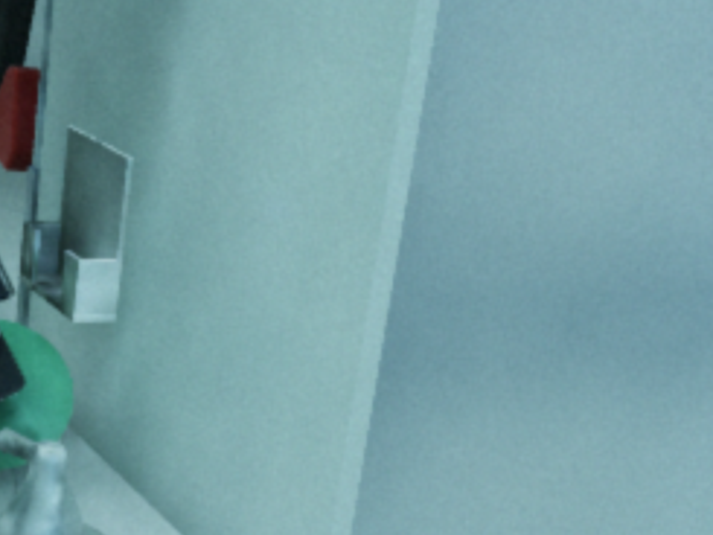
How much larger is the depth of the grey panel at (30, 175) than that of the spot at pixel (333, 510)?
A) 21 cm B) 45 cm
A
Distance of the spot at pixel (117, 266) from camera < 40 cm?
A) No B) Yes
A
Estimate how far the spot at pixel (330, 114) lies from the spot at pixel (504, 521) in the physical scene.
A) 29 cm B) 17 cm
B
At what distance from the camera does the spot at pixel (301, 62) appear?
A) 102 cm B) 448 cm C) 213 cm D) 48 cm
D
